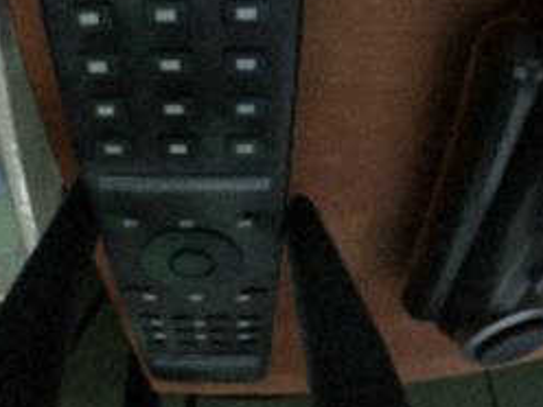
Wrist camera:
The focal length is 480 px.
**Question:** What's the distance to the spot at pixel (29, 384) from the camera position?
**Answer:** 7.0 cm

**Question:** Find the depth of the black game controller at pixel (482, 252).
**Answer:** 11.9 cm

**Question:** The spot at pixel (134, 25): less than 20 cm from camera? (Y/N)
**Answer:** Y

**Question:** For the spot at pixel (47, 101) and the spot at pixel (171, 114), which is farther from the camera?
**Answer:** the spot at pixel (47, 101)

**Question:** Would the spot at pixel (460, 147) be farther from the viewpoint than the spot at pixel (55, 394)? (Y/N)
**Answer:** Y

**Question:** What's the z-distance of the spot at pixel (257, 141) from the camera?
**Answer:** 8.7 cm

